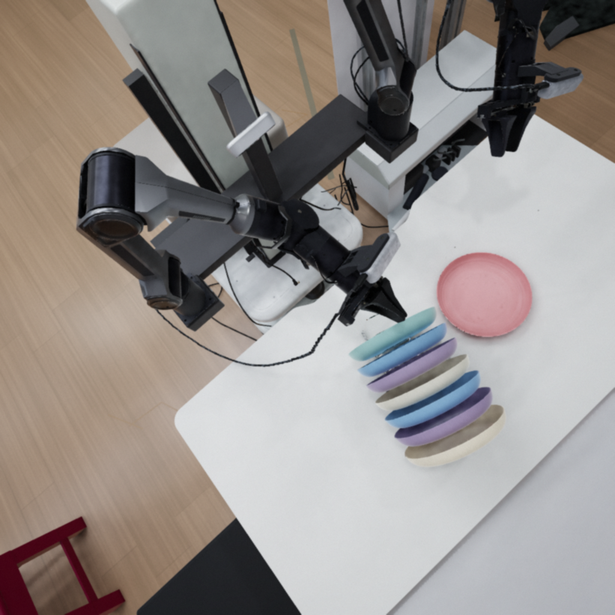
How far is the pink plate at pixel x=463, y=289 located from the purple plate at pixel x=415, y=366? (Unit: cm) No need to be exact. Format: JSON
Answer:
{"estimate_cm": 32}
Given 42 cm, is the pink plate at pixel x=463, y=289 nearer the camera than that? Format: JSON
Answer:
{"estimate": false}
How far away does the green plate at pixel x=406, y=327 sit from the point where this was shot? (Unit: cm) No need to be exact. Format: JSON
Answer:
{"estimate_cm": 71}
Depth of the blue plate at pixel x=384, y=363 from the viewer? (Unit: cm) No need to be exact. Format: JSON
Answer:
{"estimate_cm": 71}
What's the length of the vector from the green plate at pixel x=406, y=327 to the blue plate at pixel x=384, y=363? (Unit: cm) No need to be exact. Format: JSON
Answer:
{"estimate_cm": 8}
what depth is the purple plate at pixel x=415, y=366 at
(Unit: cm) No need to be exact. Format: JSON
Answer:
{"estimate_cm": 68}
